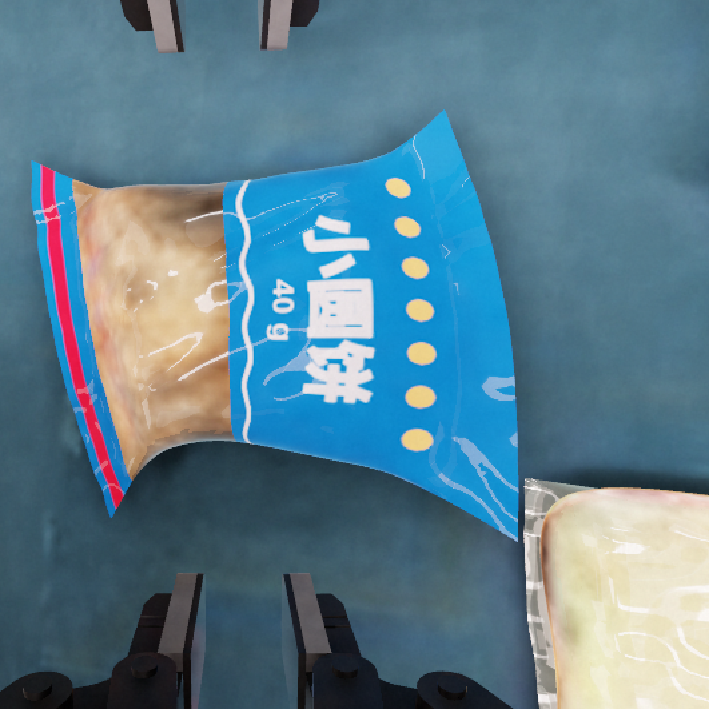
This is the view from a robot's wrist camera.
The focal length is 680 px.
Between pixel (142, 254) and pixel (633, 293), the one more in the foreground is pixel (142, 254).
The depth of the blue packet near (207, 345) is 0.176 metres.
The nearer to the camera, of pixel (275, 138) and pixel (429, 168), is pixel (429, 168).
